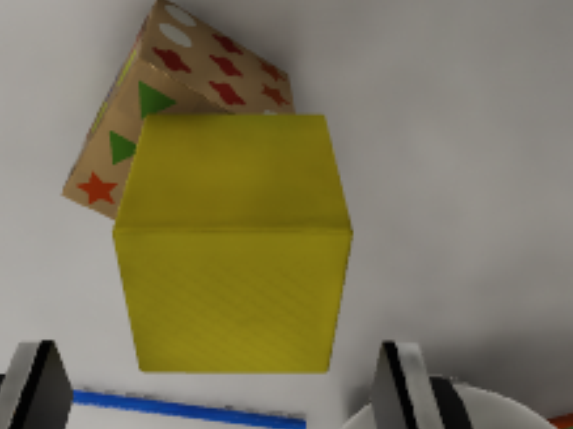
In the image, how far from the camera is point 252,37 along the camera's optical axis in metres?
0.19

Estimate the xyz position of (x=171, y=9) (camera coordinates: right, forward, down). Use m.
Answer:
(-0.038, 0.172, -0.067)

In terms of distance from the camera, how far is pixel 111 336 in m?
0.29

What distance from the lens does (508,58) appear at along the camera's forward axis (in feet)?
0.66

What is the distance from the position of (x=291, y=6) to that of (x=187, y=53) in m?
0.05

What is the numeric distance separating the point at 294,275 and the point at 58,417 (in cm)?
5.8

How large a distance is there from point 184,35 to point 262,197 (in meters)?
0.07

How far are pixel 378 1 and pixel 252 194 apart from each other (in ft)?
0.34

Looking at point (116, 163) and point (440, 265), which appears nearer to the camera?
point (116, 163)

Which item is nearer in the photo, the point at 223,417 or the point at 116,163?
the point at 116,163

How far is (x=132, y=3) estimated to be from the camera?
0.583 feet

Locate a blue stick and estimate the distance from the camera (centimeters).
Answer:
(158,406), 32.0 centimeters

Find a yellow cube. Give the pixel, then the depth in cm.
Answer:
(228,205), 11.4 cm

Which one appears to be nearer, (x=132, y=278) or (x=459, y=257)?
(x=132, y=278)

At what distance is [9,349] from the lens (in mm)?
288

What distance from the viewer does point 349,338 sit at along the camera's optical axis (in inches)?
11.71

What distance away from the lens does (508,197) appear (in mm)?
242

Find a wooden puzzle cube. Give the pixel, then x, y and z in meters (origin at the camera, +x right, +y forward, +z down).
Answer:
(210, 77), at (-0.022, 0.154, -0.040)

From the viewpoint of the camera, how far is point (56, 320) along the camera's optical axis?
27.5cm

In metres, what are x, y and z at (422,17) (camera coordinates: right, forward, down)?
(0.046, 0.189, -0.068)
